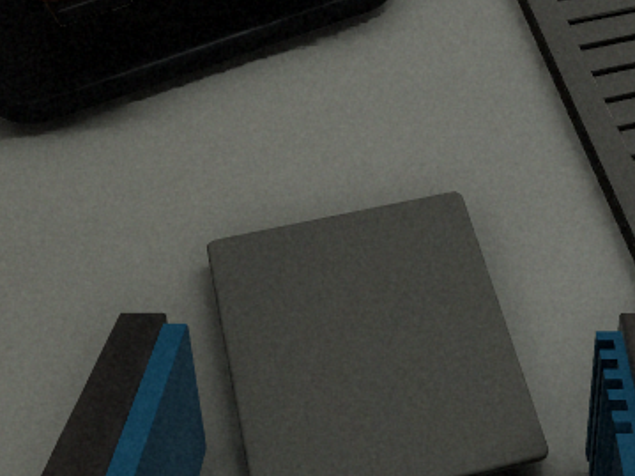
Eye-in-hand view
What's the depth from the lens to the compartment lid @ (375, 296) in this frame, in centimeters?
16.7 cm
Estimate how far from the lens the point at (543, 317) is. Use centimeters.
16.9 cm
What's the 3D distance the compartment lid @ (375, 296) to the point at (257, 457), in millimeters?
30 mm
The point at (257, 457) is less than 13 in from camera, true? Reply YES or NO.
YES
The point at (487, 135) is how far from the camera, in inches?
7.5 in
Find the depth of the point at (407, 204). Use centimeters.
17.7 cm
